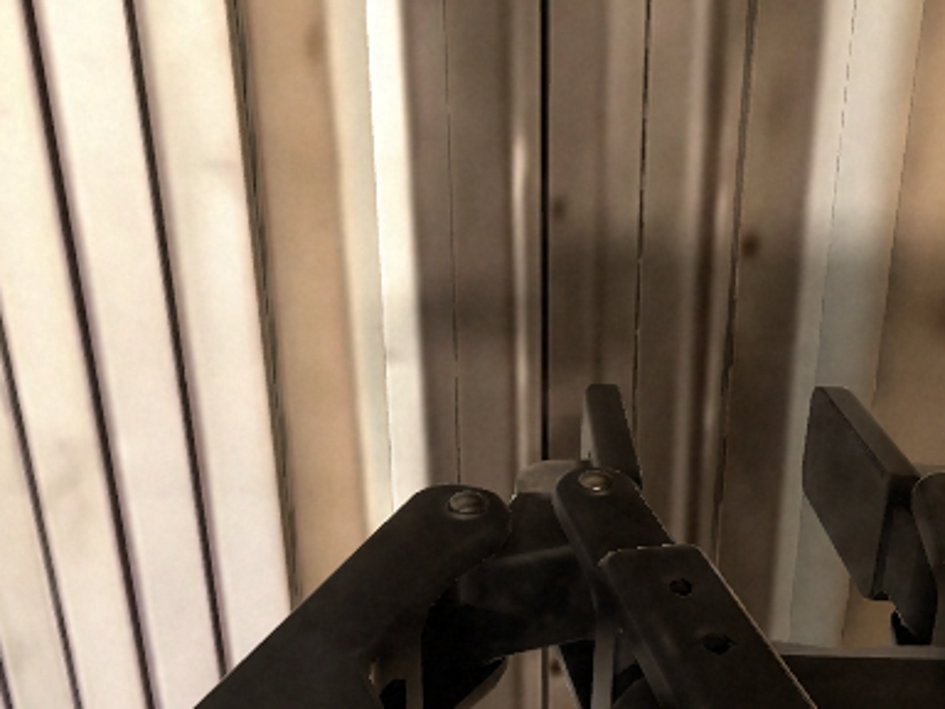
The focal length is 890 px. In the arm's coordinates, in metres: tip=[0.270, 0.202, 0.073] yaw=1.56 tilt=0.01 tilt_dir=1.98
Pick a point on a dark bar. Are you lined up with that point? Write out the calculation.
Dark bar: at (488, 262)
Going straight down, the gripper lands at: (664, 327)
Error right in the image ≈ -0.045 m
Error up in the image ≈ 0.017 m
Image right, in the arm's axes = (cos(yaw), sin(yaw)) = (cos(1.56), sin(1.56)) = (0.011, 1.000)
Image up, in the arm's axes = (-sin(yaw), cos(yaw)) = (-1.000, 0.011)
Move = error right * image right + error up * image up = -0.045 * (0.011, 1.000) + 0.017 * (-1.000, 0.011) = (-0.017, -0.045) m
Goal = tip + move = (0.270, 0.202) + (-0.017, -0.045) = (0.253, 0.157) m
Distance to move = sqrt((-0.017)^2 + (-0.045)^2) = 0.048 m
Lined up (within 0.02 m)? 0.048 >= 0.02, so no
